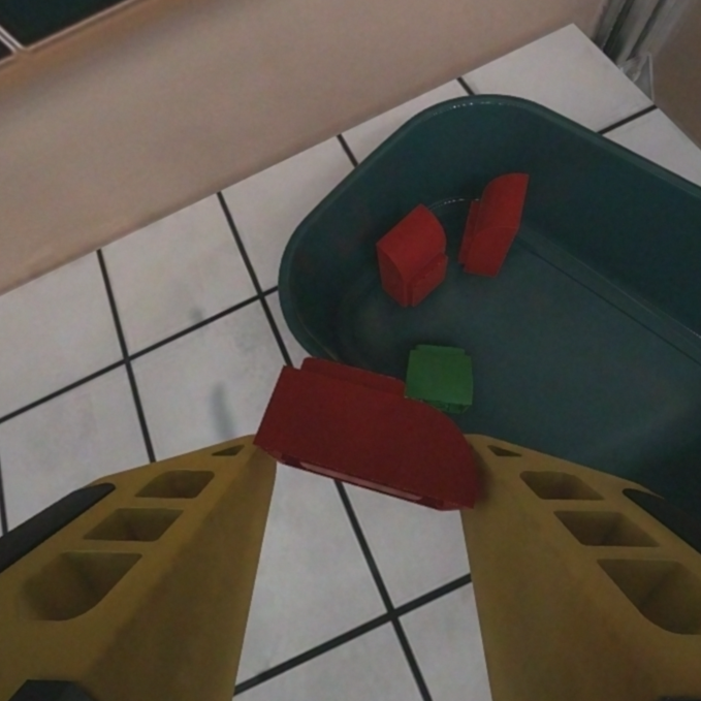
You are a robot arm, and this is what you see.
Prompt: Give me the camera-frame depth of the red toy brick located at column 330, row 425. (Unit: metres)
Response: 0.079

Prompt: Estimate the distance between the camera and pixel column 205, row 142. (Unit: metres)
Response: 0.249

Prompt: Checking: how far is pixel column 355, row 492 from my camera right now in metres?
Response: 0.199

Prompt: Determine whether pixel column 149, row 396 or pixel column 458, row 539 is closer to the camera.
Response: pixel column 458, row 539

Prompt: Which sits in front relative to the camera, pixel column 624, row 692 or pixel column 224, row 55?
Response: pixel column 624, row 692

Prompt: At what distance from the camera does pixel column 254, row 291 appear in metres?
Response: 0.248

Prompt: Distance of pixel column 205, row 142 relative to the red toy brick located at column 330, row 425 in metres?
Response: 0.247

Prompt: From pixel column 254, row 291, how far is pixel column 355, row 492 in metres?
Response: 0.145

